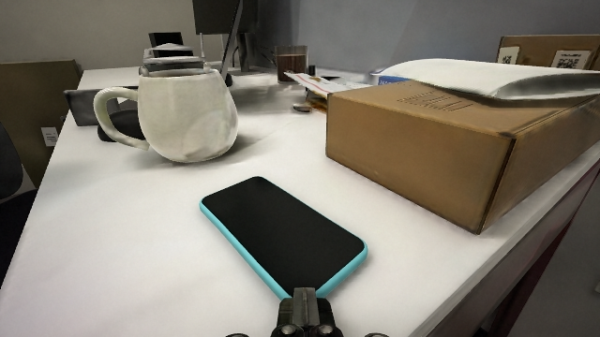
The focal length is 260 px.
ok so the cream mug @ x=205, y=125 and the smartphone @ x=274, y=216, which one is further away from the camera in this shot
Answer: the cream mug
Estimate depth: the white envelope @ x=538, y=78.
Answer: around 28.8 centimeters
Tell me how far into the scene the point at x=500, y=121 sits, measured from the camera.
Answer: around 18.7 centimeters
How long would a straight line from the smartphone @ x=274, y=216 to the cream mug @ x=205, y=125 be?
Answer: around 14.9 centimeters
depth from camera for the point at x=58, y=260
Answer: around 18.3 centimeters
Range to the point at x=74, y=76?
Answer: around 132.1 centimeters
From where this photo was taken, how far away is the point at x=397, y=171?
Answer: around 23.9 centimeters
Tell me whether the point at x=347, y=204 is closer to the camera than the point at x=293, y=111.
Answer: yes
